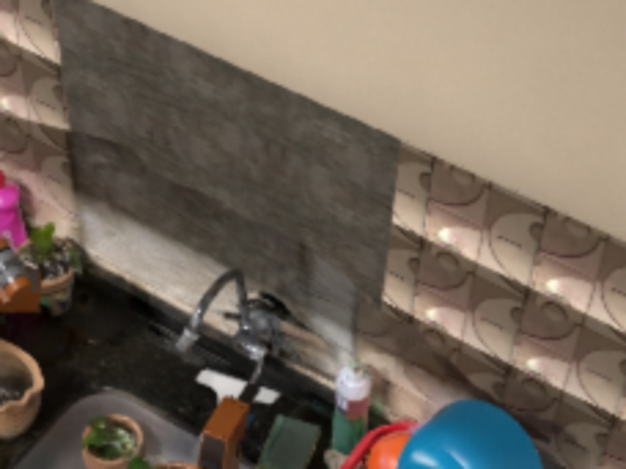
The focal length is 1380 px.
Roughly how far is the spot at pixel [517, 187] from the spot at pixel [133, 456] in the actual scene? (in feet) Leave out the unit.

3.0

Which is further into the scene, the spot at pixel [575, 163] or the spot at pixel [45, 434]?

spot at pixel [45, 434]

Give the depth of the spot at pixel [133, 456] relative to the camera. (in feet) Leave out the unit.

7.9

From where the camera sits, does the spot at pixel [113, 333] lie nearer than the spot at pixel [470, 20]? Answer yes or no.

no

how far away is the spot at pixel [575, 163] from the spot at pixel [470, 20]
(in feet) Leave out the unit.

0.8

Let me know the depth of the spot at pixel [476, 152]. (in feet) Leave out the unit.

6.2

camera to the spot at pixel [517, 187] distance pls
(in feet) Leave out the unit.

6.2

